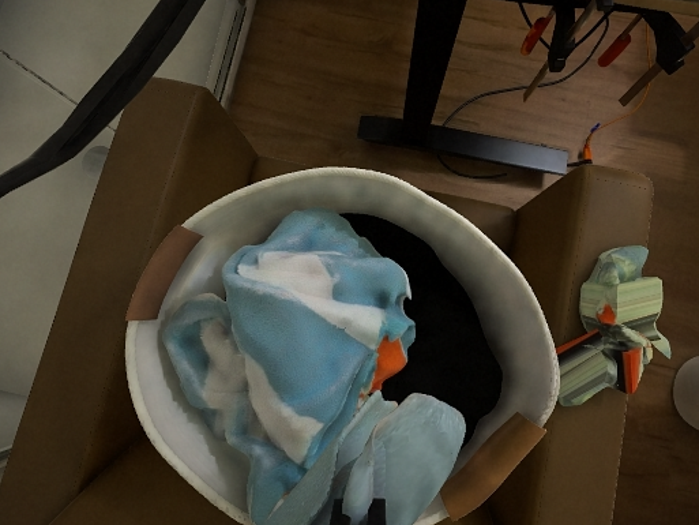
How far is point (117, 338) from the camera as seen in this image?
504 mm

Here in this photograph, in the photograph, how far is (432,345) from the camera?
43.7 centimetres

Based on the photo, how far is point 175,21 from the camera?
0.368ft

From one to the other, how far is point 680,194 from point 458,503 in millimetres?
1352

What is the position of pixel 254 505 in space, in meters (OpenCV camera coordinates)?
(-0.089, 0.230, 0.355)

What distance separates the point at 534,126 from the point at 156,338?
4.191 feet

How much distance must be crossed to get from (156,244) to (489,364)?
47.0 cm

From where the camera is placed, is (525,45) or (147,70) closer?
(147,70)

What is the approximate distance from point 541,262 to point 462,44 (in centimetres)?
104.3

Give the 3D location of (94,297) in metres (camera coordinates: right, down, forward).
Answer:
(-0.335, 0.047, 0.512)

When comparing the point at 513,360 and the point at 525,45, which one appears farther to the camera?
the point at 525,45

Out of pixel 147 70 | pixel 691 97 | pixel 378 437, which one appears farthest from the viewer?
pixel 691 97

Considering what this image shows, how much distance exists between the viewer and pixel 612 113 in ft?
3.939

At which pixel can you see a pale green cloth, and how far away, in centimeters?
(583, 360), 41.6 centimeters

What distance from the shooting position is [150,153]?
0.534 metres

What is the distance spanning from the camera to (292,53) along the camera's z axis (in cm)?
129.9

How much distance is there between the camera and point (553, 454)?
0.441 metres

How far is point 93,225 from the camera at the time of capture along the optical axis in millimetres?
526
